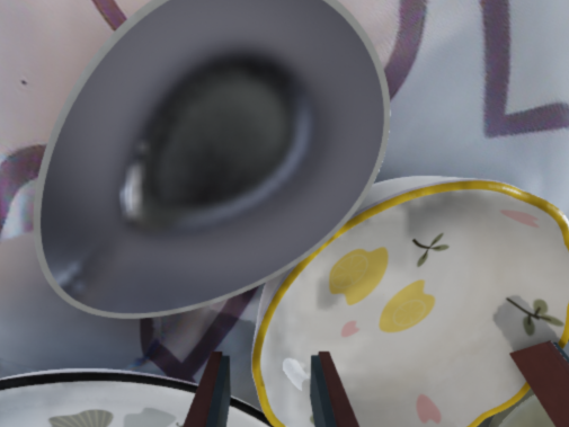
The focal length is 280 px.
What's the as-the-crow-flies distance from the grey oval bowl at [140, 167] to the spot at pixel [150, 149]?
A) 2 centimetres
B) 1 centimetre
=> B) 1 centimetre
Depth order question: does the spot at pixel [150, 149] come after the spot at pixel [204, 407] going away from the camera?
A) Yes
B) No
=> A) Yes
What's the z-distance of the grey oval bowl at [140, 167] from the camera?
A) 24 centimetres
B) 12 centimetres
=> B) 12 centimetres
